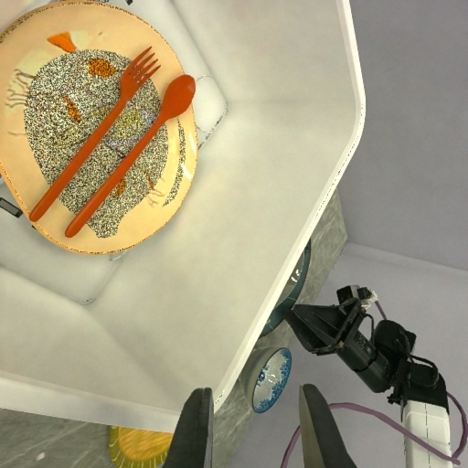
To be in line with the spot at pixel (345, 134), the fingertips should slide 11.1 cm to the right.
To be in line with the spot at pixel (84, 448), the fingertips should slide 18.0 cm to the left.
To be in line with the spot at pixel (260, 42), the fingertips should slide 1.9 cm to the right.
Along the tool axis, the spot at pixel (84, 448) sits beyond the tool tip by 18.9 cm.
